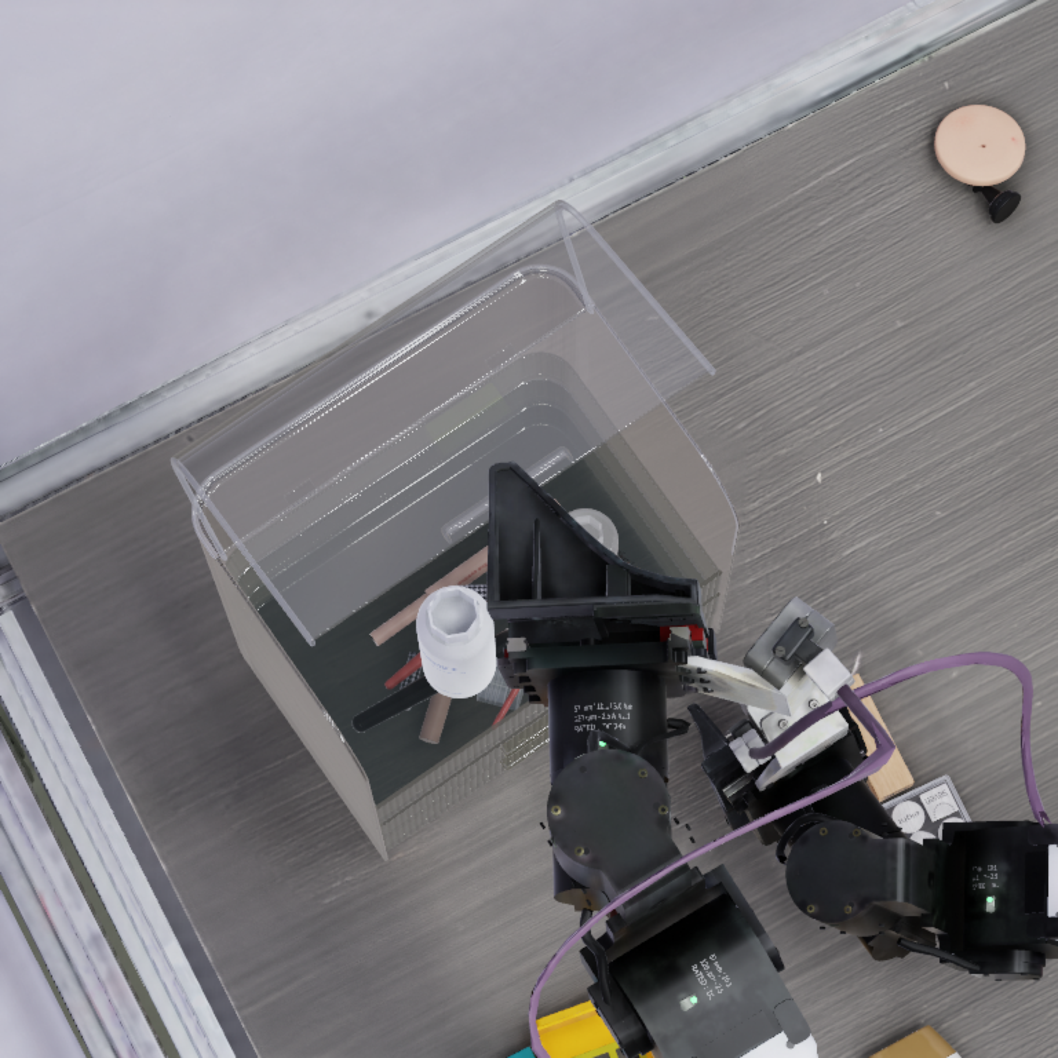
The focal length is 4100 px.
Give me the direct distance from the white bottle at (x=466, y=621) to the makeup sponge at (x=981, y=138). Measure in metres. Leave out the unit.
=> 0.53
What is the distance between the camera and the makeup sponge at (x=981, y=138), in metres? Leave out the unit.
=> 2.56
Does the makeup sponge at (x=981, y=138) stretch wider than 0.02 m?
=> Yep.
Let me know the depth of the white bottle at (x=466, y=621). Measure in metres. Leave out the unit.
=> 2.26
